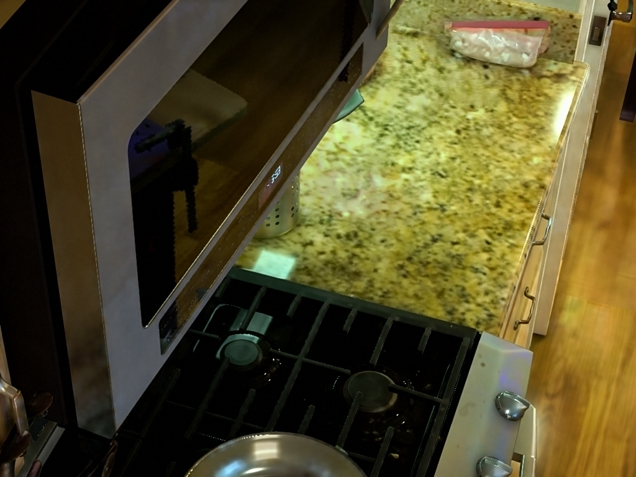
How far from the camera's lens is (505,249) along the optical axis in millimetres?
2241

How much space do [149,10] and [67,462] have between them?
950mm

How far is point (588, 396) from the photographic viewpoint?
10.514ft

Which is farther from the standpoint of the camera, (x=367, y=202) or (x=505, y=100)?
(x=505, y=100)

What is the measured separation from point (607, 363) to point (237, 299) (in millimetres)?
1404

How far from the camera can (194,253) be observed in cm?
130.4

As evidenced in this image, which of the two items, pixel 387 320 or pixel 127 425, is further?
pixel 387 320

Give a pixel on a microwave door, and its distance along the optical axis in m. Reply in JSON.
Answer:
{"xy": [228, 108], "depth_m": 1.272}

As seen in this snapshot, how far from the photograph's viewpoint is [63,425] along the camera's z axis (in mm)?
1282

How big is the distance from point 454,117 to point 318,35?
1070 millimetres

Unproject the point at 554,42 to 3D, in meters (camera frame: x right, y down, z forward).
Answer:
(0.451, -0.373, 2.603)

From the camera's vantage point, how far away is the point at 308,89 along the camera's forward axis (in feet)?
4.841

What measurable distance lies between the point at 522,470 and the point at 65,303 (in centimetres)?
103.5

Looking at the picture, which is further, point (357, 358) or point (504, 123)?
point (504, 123)

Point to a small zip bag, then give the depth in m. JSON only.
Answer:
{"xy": [473, 35], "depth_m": 2.600}

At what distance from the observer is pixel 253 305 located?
2.098 meters

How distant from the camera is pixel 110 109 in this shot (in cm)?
104.2

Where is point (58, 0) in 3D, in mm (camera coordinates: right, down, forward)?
(-206, -189, 1086)

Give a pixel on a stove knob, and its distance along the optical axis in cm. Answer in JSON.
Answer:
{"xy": [513, 404], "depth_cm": 197.9}

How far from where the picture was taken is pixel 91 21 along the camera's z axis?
1073 millimetres

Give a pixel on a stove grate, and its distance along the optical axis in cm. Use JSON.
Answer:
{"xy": [311, 291], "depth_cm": 213.6}
